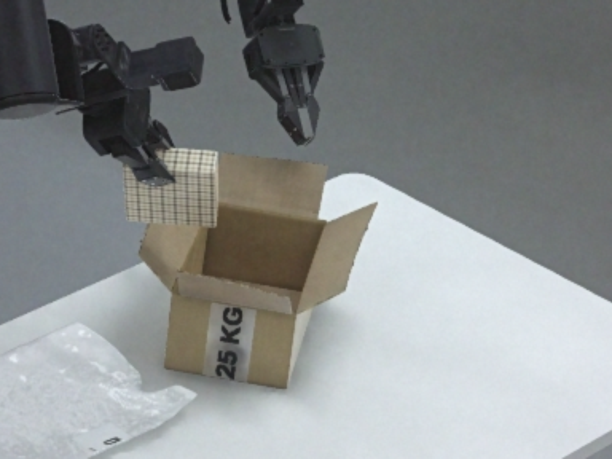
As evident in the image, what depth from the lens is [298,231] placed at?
378.8 centimetres

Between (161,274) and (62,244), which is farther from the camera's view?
(62,244)

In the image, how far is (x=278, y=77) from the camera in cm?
378.4

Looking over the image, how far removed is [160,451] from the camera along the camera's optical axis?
3.511 meters

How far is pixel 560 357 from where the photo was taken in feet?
12.357

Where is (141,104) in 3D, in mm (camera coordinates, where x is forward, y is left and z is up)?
(3435, 177, 134)

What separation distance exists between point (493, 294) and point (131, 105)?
25.77 inches

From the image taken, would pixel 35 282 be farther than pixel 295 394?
Yes

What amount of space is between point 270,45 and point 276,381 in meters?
0.412

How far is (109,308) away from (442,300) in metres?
0.405

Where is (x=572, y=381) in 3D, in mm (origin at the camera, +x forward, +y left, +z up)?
(3723, -310, -177)

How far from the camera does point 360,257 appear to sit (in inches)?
154.40

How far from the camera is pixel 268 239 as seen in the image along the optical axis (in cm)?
379.9

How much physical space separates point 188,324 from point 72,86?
1.354 ft

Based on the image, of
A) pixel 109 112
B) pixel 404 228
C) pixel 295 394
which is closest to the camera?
pixel 109 112

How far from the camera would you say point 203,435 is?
11.637ft

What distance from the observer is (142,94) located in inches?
135.58
